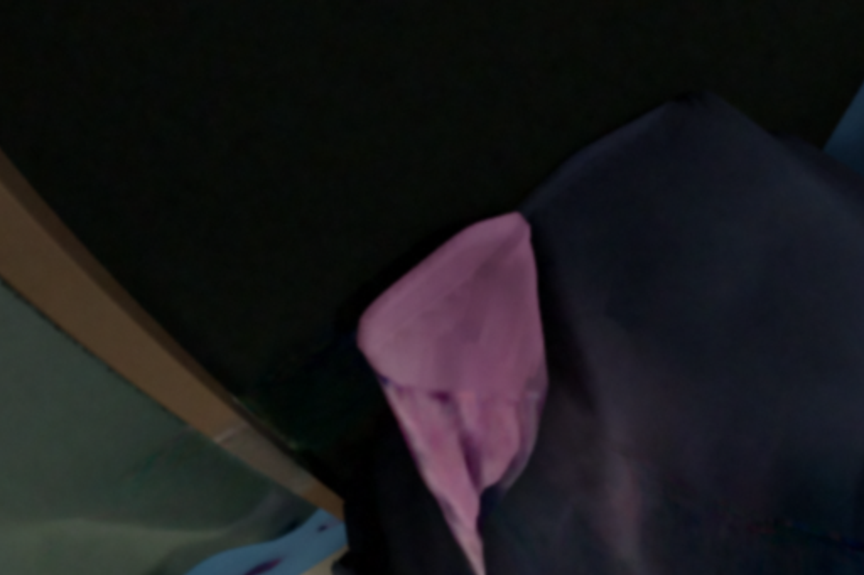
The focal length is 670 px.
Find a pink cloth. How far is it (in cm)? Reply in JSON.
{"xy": [429, 327], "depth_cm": 27.5}
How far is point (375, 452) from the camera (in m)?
0.372
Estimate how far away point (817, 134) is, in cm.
76.1
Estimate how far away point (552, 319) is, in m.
0.285
